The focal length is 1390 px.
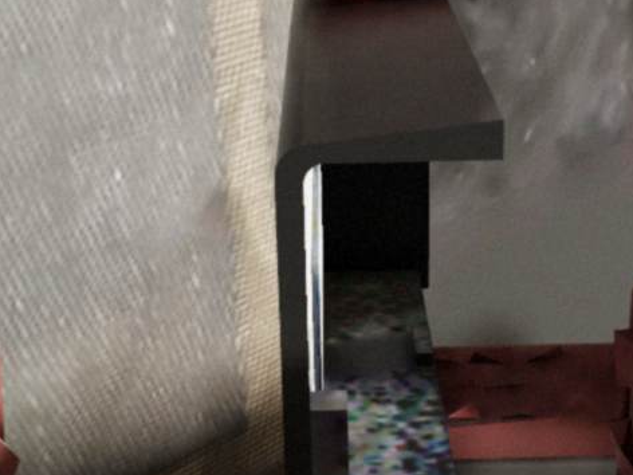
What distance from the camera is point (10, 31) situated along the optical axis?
1.038 feet

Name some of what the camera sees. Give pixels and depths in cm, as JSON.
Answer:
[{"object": "black battery cover", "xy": [342, 130], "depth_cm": 6.8}]

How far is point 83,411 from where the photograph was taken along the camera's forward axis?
359 mm

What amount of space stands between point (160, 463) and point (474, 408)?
28.1 centimetres

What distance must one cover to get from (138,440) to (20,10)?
0.12m

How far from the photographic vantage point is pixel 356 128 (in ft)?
0.22

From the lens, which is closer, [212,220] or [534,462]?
[534,462]

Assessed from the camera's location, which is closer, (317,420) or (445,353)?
(317,420)

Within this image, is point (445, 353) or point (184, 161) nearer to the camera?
point (445, 353)

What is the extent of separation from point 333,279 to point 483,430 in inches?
1.13

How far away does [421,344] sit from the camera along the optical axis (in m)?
0.12

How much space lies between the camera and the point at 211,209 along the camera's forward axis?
1.227ft

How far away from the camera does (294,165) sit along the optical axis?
0.218ft

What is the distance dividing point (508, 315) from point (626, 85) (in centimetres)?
10.0

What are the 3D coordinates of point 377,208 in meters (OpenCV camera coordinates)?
(0.006, -0.003, 0.132)

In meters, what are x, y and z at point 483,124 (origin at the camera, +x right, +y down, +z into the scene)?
(0.008, -0.005, 0.066)

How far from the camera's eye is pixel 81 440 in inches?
14.18

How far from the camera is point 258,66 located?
1.227 feet
